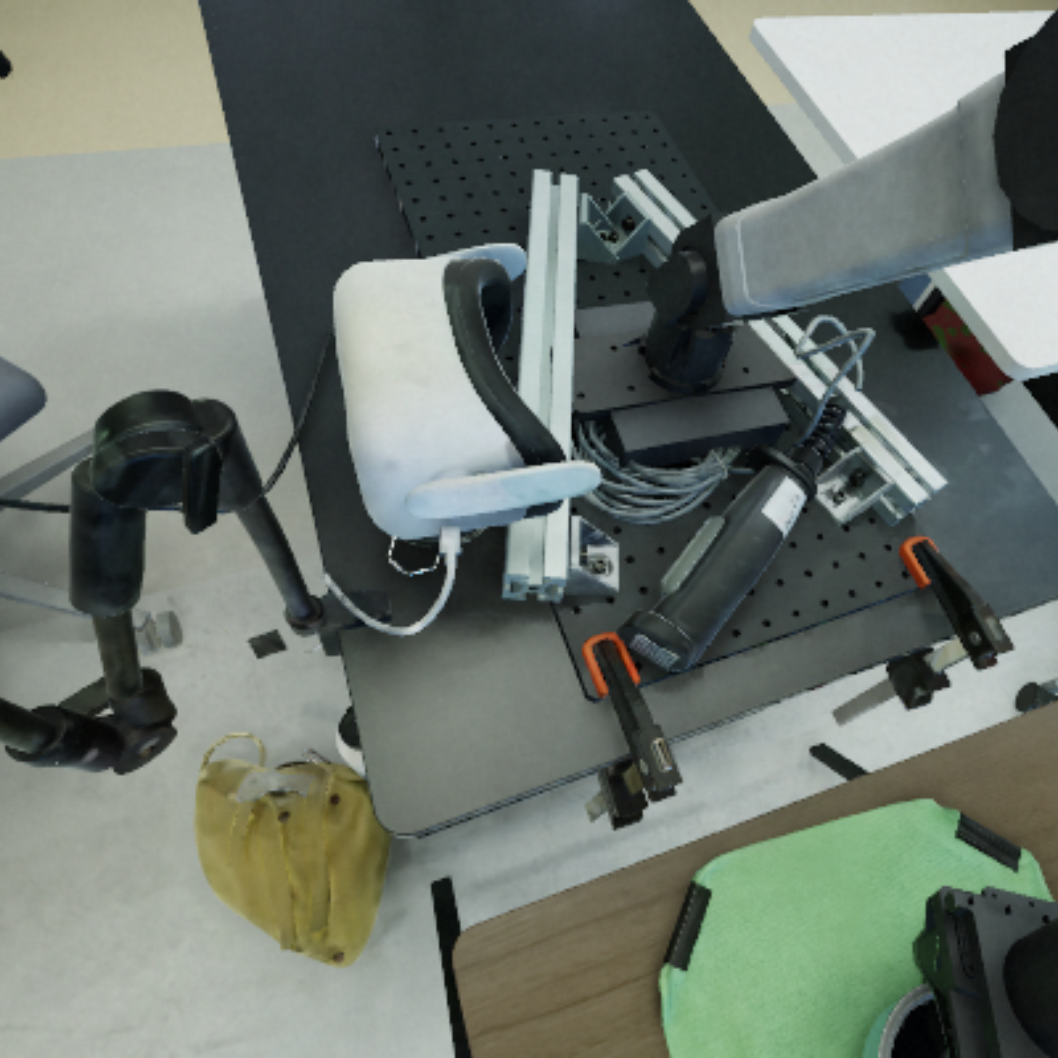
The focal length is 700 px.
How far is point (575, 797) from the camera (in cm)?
113.0
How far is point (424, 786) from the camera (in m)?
0.418
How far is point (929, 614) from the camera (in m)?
0.539
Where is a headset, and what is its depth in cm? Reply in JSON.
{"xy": [416, 448], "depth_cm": 34.6}
